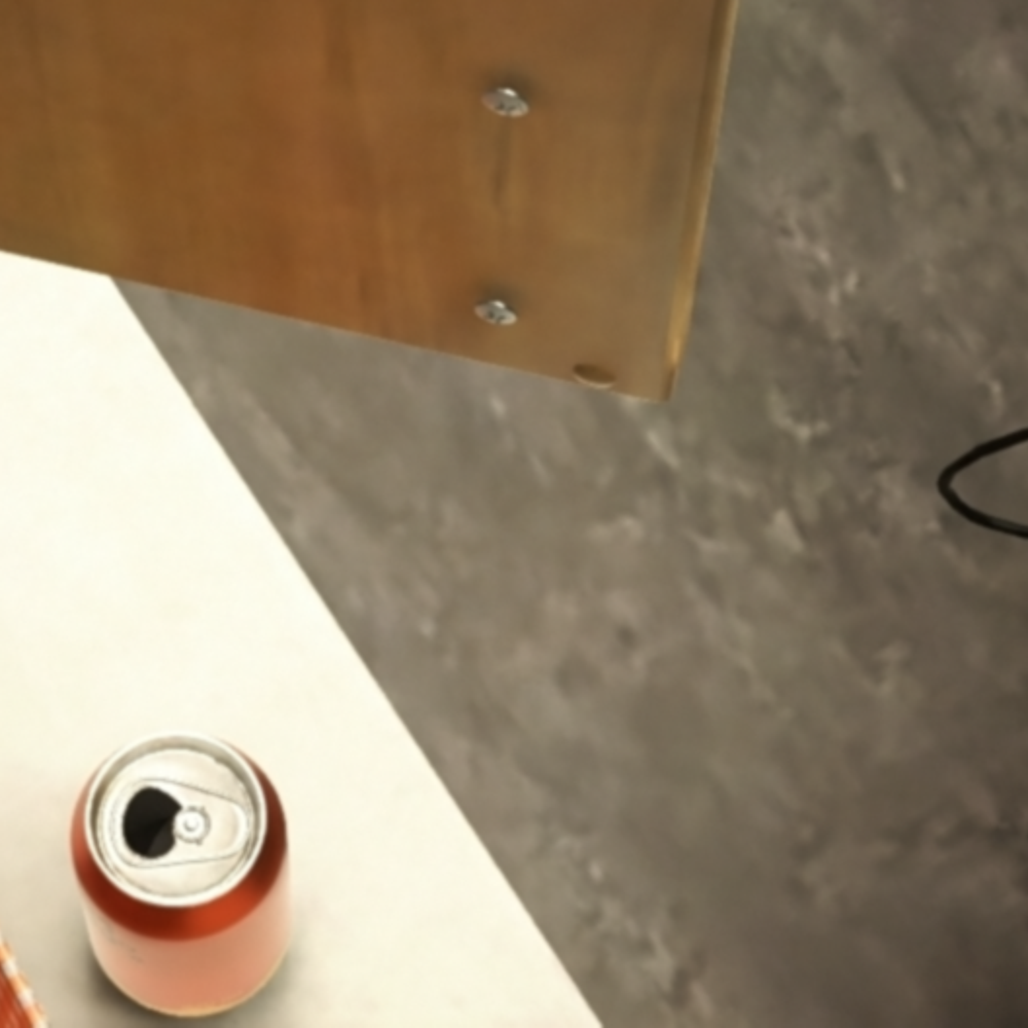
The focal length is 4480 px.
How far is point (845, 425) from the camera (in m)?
2.430
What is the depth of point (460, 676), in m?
2.386
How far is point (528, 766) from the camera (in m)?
2.365
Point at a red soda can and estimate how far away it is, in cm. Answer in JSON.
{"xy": [158, 908], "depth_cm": 132.9}
